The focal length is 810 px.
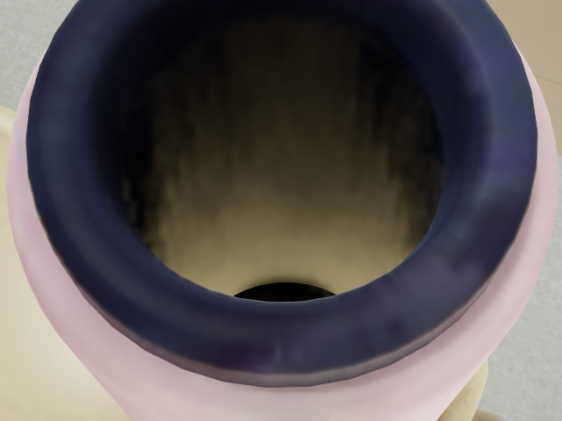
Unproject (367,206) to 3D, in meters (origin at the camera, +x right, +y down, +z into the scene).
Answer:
(0.010, 0.000, 0.097)

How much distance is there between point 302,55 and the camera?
67 millimetres

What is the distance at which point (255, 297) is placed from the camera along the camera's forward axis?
164mm

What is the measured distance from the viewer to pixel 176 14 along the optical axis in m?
0.06

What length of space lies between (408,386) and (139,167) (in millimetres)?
29

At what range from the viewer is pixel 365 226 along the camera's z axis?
4.15 inches

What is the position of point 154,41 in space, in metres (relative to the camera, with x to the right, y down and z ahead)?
(-0.009, -0.012, 0.057)

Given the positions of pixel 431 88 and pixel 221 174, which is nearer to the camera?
pixel 431 88

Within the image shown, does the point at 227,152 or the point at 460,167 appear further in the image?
the point at 227,152

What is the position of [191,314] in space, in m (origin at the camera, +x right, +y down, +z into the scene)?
(-0.005, 0.006, 0.046)

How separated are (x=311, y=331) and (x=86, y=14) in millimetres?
26

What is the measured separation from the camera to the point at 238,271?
14.4 centimetres

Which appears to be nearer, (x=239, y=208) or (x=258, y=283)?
(x=239, y=208)

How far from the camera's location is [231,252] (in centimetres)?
12.8

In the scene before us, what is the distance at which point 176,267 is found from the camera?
0.352 feet

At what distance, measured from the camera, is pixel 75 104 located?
5.1 centimetres

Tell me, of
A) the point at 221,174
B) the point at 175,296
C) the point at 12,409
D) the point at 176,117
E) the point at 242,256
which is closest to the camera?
the point at 175,296

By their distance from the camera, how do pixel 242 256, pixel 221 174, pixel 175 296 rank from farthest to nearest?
pixel 242 256 → pixel 221 174 → pixel 175 296

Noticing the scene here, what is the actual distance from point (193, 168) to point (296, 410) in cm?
4.0

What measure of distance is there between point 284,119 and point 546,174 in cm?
3.2

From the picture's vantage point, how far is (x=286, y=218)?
117mm

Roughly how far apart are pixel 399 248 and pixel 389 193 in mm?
13
